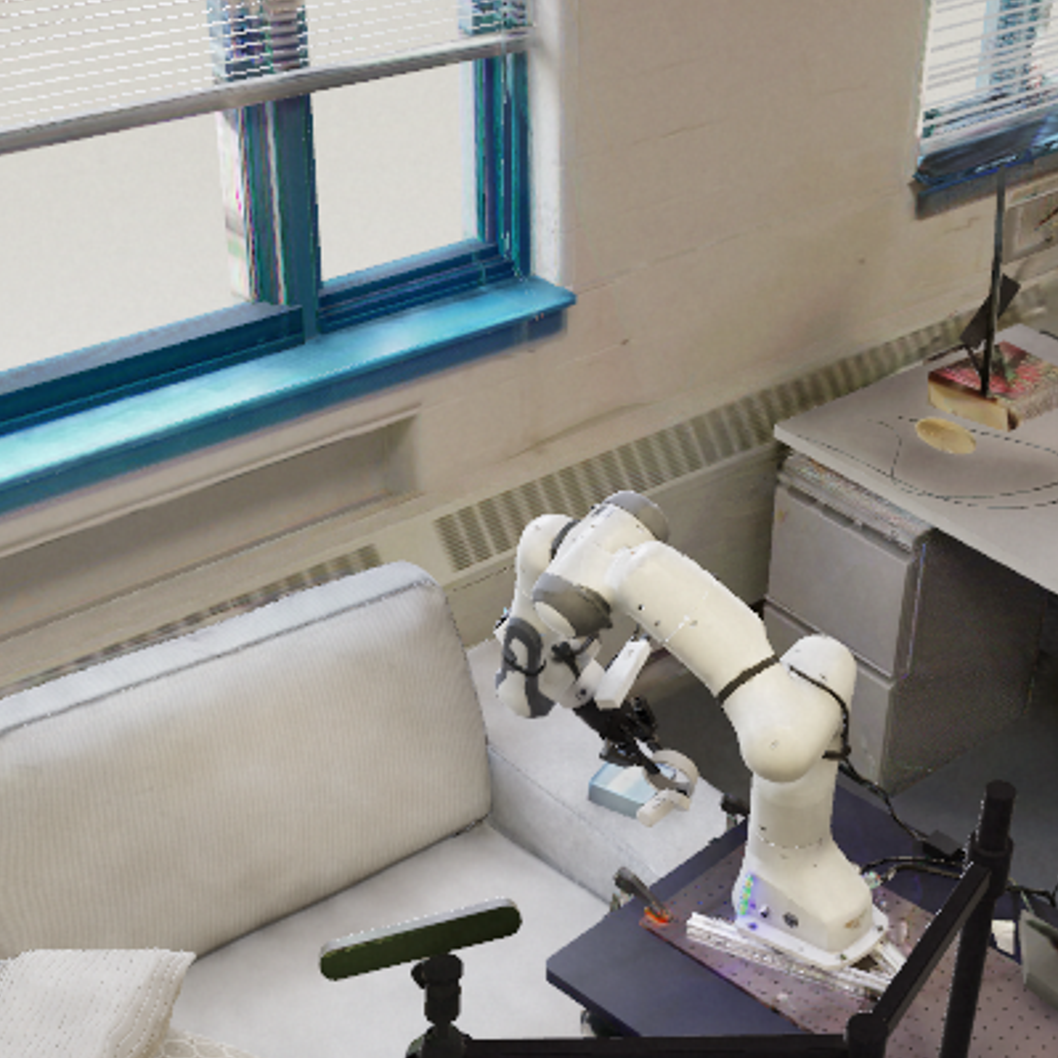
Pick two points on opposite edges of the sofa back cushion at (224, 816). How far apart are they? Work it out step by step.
Actual size ≈ 49.3 cm
Edge pixels: (161, 642), (263, 925)
Size in pixels = √((263 - 161)² + (925 - 642)²) = 301 px
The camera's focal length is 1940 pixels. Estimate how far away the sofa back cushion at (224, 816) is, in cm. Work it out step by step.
Distance from the camera = focal length · actual size / size in pixels = 1940 · 49.3 / 301 = 317.7 cm
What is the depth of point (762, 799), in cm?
258.0
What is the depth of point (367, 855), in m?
3.268
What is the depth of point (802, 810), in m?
2.566
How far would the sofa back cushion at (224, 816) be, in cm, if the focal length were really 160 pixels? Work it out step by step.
Distance from the camera = focal length · actual size / size in pixels = 160 · 49.3 / 301 = 26.2 cm
